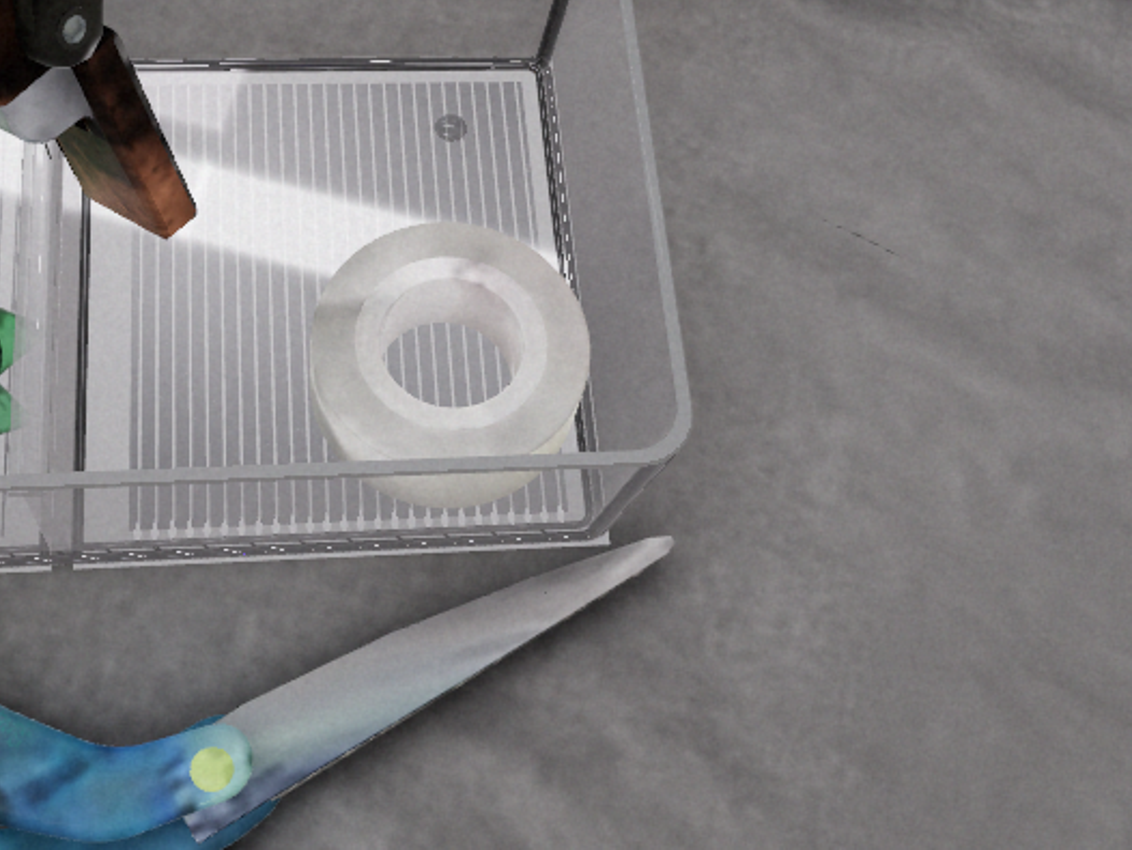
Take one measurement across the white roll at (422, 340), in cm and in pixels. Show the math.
Actual size ≈ 5.3 cm
Edge pixels: (310, 345), (589, 334)
Apparent size = sqrt((589 - 310)^2 + (345 - 334)^2) = 279 px
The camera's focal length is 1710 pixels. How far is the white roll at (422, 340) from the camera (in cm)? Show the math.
Depth = focal length * actual size / apparent size = 1710 * 5.3 / 279 = 32.5 cm
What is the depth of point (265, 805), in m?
0.299
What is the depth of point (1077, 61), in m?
0.400
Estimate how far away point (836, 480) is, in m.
0.347
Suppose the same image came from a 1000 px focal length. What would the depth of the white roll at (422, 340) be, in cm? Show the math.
Depth = focal length * actual size / apparent size = 1000 * 5.3 / 279 = 19.0 cm
